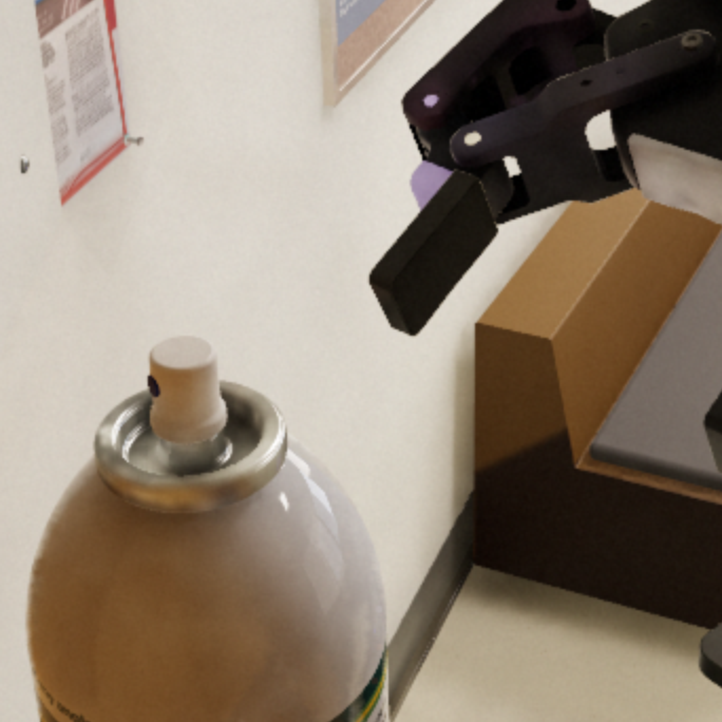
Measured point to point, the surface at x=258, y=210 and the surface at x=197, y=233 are 0.13 m apart.
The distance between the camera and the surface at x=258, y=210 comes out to 1.65 m.
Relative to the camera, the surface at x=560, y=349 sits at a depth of 2.33 m.
